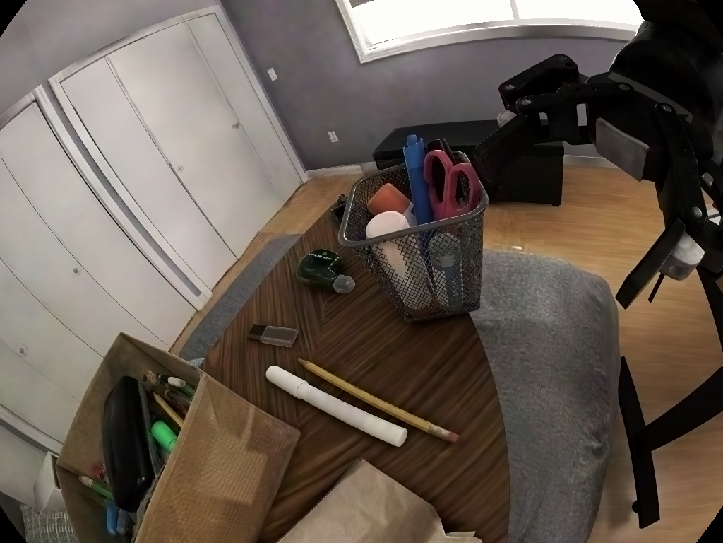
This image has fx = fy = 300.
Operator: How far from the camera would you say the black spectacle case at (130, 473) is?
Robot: roughly 143 mm
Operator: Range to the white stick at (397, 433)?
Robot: roughly 180 mm
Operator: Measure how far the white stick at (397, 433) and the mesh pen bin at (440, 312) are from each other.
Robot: roughly 106 mm
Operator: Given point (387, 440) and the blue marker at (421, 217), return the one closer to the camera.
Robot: point (387, 440)
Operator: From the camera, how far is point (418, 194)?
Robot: roughly 220 mm
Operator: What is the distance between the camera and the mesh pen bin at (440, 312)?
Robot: roughly 242 mm
